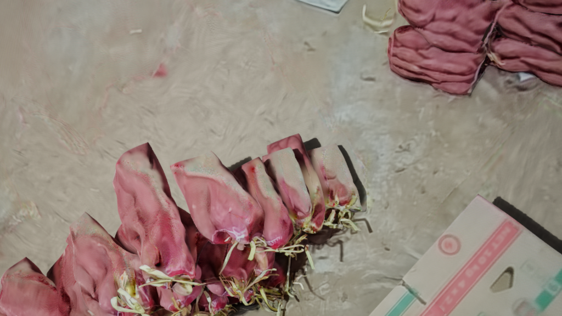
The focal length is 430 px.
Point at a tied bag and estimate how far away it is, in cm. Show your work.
Location: (139, 169)
Opposite edges: (132, 148), (171, 291)
Size in the image = sqrt((171 - 132)^2 + (291 - 148)^2) = 148 px
Physical size ≈ 38.8 cm
Depth = focal length * physical size / size in the image = 430 * 38.8 / 148 = 112.7 cm
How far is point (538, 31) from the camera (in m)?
1.31
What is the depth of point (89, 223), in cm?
116.2
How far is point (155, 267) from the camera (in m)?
0.99
